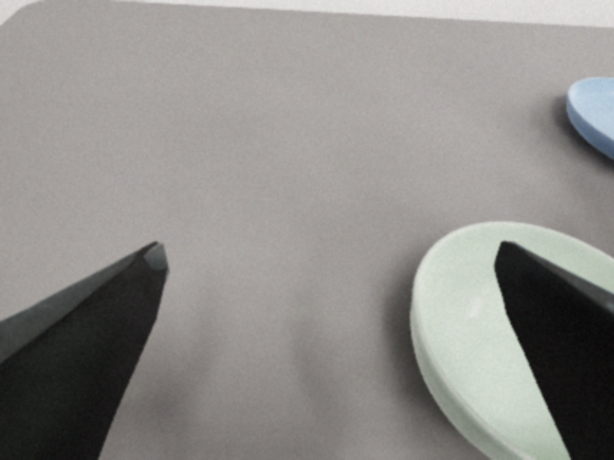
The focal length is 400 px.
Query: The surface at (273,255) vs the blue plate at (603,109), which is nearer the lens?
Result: The surface at (273,255) is nearer the lens.
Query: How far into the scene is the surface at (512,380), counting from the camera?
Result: 8 in or so.
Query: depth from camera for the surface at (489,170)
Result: Close to 14 in.
